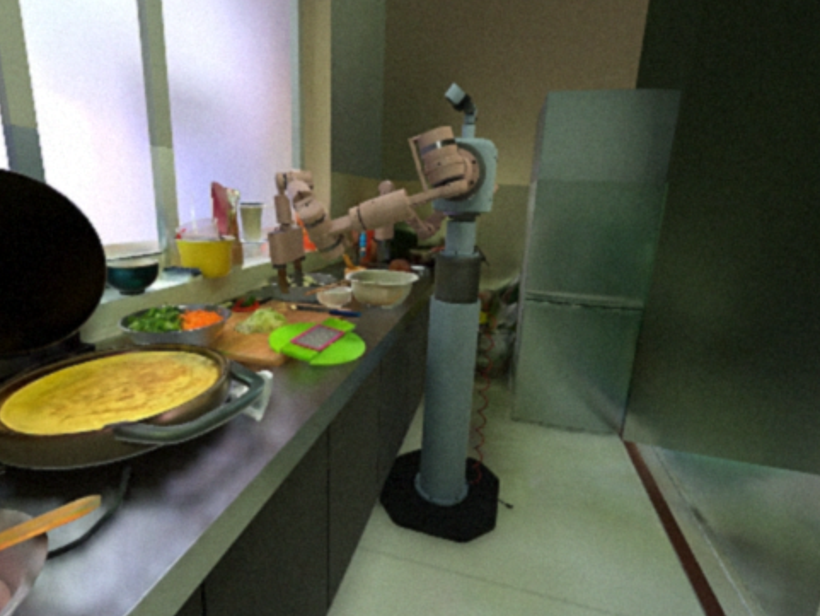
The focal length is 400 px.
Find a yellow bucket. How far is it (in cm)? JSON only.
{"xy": [215, 253], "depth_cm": 123.5}
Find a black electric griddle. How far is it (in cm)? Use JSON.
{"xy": [29, 302], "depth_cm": 72.2}
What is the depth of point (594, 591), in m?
1.21
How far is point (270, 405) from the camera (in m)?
0.77
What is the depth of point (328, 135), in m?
2.01
